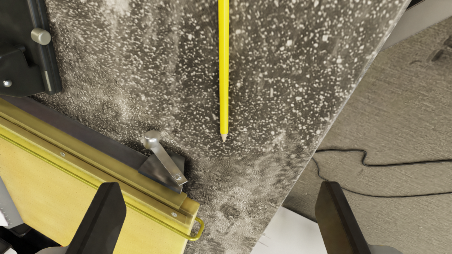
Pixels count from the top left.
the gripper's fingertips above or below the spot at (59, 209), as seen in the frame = above
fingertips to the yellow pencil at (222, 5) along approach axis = 0.103 m
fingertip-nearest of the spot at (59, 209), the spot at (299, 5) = the spot at (299, 5)
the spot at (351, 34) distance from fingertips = 0.121 m
